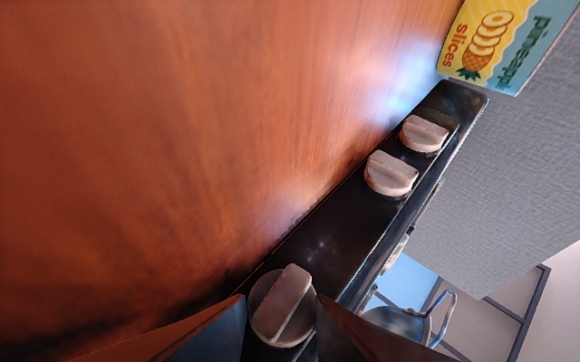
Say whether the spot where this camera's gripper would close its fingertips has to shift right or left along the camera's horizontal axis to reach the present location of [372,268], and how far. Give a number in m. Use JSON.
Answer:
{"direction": "right", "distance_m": 0.042}

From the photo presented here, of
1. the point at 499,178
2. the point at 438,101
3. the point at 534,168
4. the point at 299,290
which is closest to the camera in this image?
the point at 299,290

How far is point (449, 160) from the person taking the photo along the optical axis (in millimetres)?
177

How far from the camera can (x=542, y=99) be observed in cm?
24.4

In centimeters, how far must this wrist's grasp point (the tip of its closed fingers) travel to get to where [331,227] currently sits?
4.5

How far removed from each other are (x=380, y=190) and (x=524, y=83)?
0.407 ft

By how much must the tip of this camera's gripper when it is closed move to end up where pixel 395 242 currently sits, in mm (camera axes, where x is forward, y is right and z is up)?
(35, 58, 14)

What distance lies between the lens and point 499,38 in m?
0.157

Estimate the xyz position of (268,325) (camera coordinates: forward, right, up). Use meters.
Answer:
(0.084, -0.007, -0.047)

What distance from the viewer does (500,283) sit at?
0.393 meters

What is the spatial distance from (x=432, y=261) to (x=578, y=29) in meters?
0.372

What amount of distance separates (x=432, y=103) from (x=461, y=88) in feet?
0.141

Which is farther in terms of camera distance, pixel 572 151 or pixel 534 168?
pixel 534 168

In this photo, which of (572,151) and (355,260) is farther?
(572,151)

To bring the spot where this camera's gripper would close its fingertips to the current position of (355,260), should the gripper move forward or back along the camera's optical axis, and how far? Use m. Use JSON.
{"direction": "forward", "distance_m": 0.019}

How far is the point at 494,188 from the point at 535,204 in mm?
41

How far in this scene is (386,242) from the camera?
0.127m

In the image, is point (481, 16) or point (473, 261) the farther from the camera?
point (473, 261)

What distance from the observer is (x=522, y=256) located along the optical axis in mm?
345

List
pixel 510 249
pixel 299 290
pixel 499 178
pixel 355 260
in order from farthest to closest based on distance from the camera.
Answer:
pixel 510 249 → pixel 499 178 → pixel 355 260 → pixel 299 290

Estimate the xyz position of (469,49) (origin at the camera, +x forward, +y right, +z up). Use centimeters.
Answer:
(16.9, 11.9, 8.7)

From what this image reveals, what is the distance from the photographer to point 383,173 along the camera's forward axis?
139 millimetres

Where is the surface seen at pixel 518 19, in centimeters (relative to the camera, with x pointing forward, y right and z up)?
(15.0, 13.4, 9.5)

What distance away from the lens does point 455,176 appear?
13.57 inches

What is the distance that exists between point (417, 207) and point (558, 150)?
233 mm

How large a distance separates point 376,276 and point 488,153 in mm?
277

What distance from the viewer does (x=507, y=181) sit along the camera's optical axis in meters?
0.306
